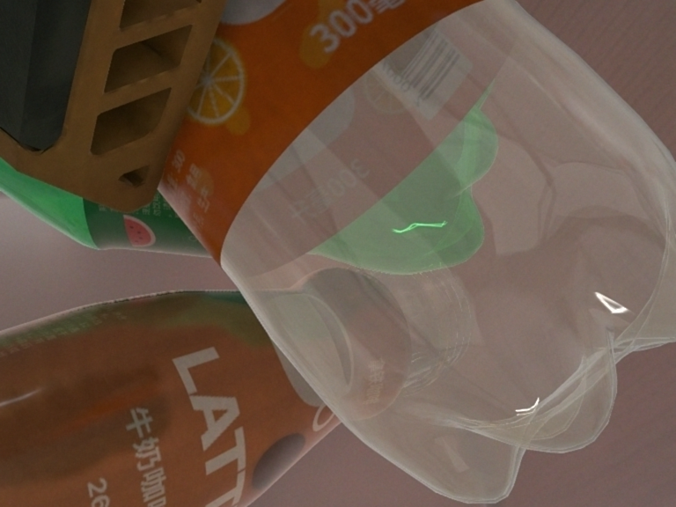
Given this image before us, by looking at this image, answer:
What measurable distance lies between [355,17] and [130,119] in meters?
0.032

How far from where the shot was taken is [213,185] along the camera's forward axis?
0.129 metres

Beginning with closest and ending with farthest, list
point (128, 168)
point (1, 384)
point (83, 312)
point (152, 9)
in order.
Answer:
1. point (152, 9)
2. point (128, 168)
3. point (1, 384)
4. point (83, 312)

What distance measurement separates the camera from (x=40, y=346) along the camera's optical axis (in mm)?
191

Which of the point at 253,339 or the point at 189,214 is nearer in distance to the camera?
the point at 189,214

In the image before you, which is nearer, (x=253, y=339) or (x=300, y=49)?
(x=300, y=49)

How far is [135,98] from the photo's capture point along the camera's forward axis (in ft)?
0.375

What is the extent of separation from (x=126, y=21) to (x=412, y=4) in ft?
0.124

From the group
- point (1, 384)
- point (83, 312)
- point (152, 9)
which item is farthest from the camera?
point (83, 312)

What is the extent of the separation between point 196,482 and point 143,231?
7.4 cm

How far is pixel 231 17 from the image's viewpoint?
0.123m

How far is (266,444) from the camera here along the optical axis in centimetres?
21.1

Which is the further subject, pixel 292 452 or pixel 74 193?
pixel 292 452

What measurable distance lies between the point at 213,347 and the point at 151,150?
0.280 feet

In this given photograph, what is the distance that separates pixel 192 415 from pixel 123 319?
1.00 inches

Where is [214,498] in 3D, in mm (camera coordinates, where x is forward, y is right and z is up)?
(202, -26, -51)

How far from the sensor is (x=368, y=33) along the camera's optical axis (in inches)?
4.72

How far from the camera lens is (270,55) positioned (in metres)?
0.121

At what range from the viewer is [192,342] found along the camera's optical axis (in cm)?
20.5

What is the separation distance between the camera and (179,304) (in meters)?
0.215

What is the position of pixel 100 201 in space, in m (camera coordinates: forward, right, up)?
(0.131, -0.032, 0.007)

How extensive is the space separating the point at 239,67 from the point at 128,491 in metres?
0.097

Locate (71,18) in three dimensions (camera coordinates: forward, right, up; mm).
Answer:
(94, -26, 23)
